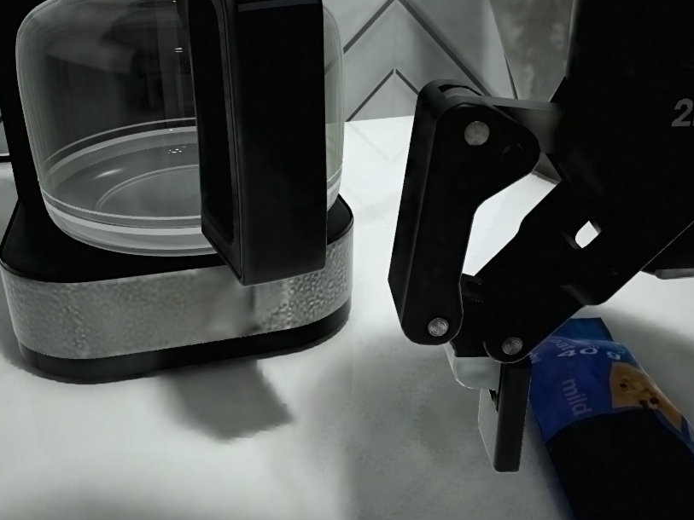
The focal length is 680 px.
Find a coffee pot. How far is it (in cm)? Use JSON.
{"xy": [134, 129], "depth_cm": 21.6}
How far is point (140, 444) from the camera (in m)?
0.228
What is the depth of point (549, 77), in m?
0.427
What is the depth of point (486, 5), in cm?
58.3
